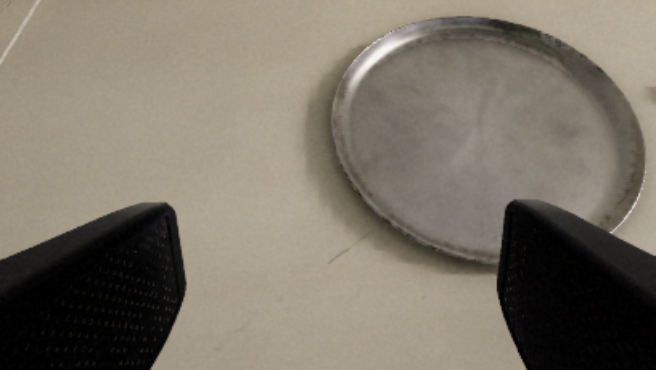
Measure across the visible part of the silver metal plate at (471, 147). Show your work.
Real size ≈ 25.9 cm
Opposite edges: (345, 174), (625, 96)
Size in pixels = sqrt((625 - 345)^2 + (174 - 96)^2) = 291 px
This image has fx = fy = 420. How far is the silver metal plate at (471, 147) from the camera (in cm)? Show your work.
Distance from the camera = focal length * real size / size in pixels = 420 * 25.9 / 291 = 37.4 cm
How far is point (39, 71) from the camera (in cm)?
41.7
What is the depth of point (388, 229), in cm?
31.5
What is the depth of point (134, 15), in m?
0.47
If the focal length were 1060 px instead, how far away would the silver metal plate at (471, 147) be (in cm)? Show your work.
Distance from the camera = focal length * real size / size in pixels = 1060 * 25.9 / 291 = 94.3 cm
